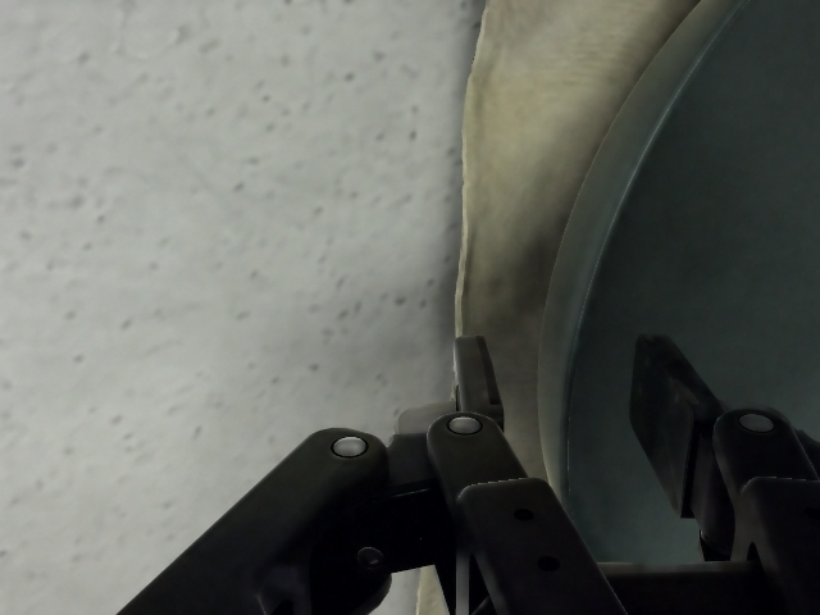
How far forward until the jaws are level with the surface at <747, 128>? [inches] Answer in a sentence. Along the tool axis, the surface at <747, 128> sits beyond the tool tip by 1.8 inches.
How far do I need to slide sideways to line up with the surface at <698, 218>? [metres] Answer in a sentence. The side-to-side move that centers the gripper on the surface at <698, 218> is 0.041 metres to the right.
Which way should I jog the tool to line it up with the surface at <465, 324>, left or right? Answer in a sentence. From the hand's current position, the surface at <465, 324> is to the left.
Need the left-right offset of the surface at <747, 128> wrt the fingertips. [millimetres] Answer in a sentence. Centering the tool tip on the surface at <747, 128> calls for a sideways translation of 52 millimetres to the right.
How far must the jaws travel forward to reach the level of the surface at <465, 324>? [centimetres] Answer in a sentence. The approach-axis offset between the TCP and the surface at <465, 324> is 2.2 centimetres.
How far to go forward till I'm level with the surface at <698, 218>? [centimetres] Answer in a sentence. Along the gripper's pointing direction, the surface at <698, 218> lies ahead of the fingertips by 4.1 centimetres.
